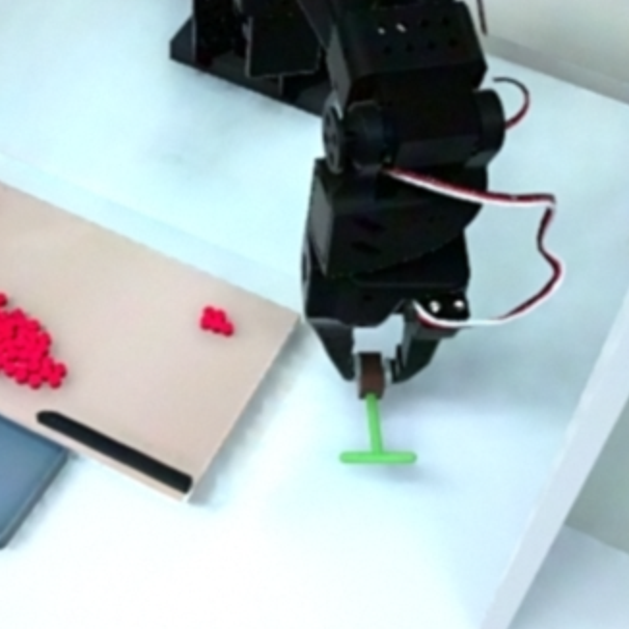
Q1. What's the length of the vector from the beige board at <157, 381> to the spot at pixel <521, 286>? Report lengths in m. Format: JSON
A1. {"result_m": 0.200}

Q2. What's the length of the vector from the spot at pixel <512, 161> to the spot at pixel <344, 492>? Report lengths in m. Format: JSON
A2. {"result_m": 0.233}

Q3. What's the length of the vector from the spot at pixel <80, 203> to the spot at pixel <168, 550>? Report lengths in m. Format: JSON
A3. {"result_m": 0.206}

